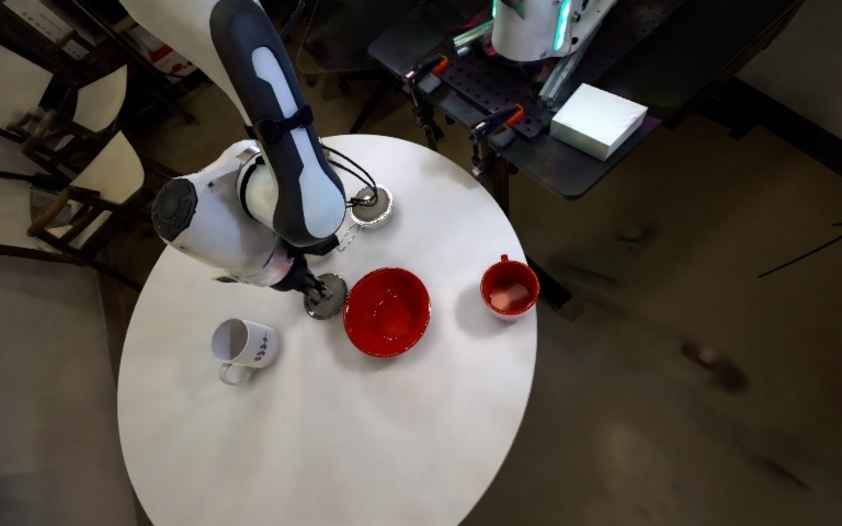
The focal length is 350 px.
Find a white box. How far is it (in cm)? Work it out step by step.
Position in the image: (616, 119)
Opposite edges: (564, 105), (629, 136)
Size in the image = √((629 - 564)² + (136 - 105)²) = 72 px
True size ≈ 11.3 cm
Distance from the camera = focal length · true size / size in the image = 350 · 11.3 / 72 = 54.9 cm
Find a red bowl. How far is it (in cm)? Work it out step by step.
Position in the image: (376, 302)
Opposite edges: (387, 267), (387, 356)
Size in the image = 356 - 267 = 89 px
True size ≈ 16.2 cm
Distance from the camera = focal length · true size / size in the image = 350 · 16.2 / 89 = 63.7 cm
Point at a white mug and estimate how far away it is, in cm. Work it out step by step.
Position in the image: (232, 346)
Opposite edges: (222, 321), (257, 366)
Size in the image = √((257 - 222)² + (366 - 321)²) = 57 px
True size ≈ 10.8 cm
Distance from the camera = focal length · true size / size in the image = 350 · 10.8 / 57 = 66.3 cm
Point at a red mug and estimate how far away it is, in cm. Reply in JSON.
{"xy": [519, 287], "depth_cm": 64.0}
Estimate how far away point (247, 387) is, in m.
0.70
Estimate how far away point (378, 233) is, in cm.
75.6
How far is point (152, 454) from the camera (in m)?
0.70
